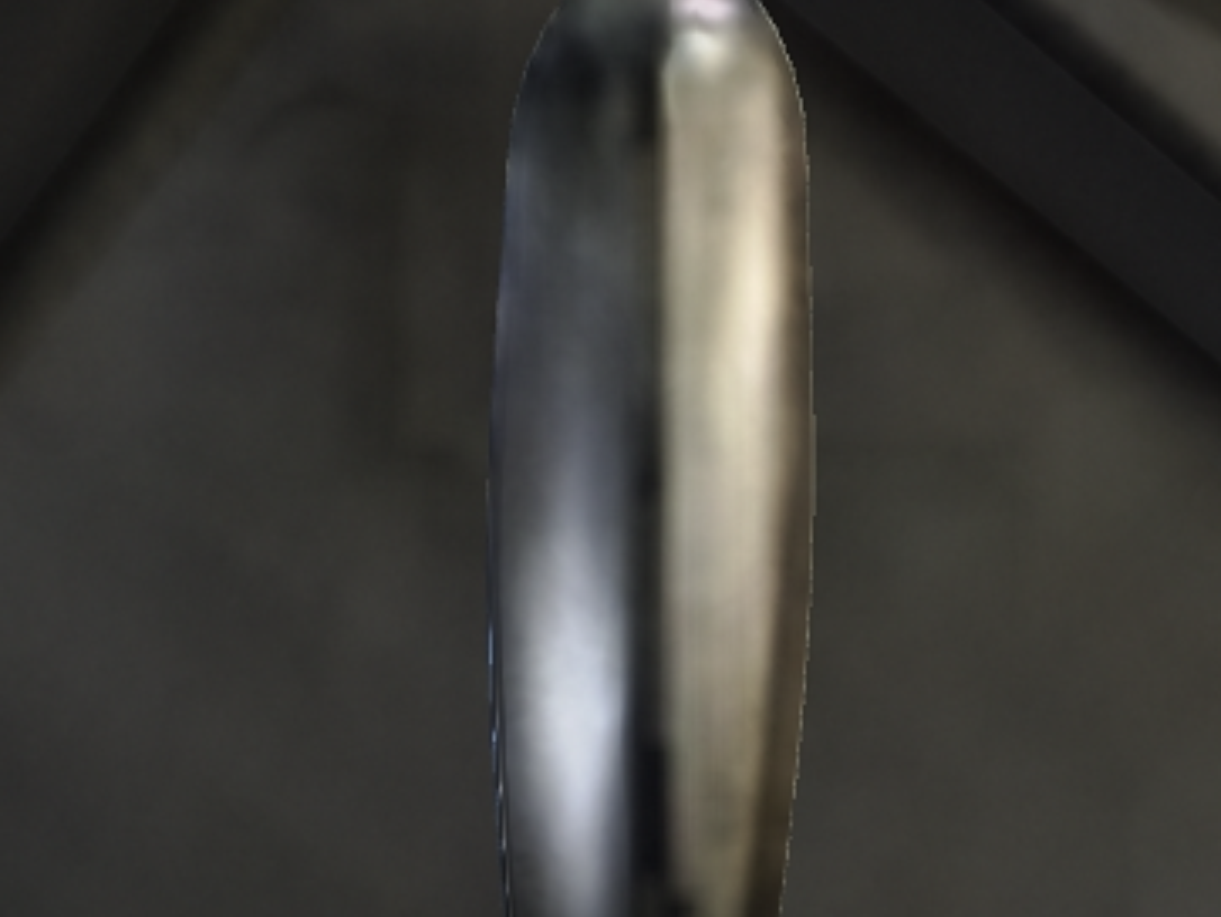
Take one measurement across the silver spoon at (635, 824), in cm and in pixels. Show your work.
True span: about 1.3 cm
Edges: (496, 824), (792, 824)
Span in pixels = 792 - 496 = 296 px
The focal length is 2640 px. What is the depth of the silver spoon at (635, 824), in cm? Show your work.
Depth = focal length * true span / span in pixels = 2640 * 1.3 / 296 = 11.6 cm
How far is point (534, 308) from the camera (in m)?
0.104
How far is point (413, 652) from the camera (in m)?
0.196
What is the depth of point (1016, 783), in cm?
20.2
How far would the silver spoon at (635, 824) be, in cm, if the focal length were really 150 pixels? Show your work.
Depth = focal length * true span / span in pixels = 150 * 1.3 / 296 = 0.7 cm
